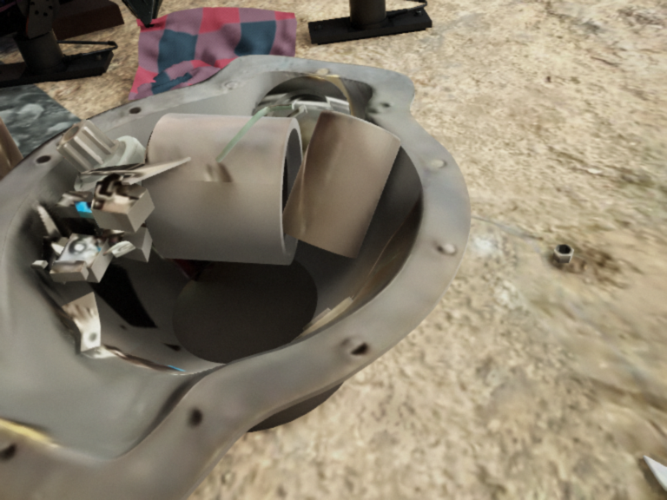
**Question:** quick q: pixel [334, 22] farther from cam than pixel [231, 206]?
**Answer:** Yes.

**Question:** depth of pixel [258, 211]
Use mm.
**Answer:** I'd estimate 394 millimeters.

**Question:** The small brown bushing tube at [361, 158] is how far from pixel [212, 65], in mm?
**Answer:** It comes to 588 millimeters.

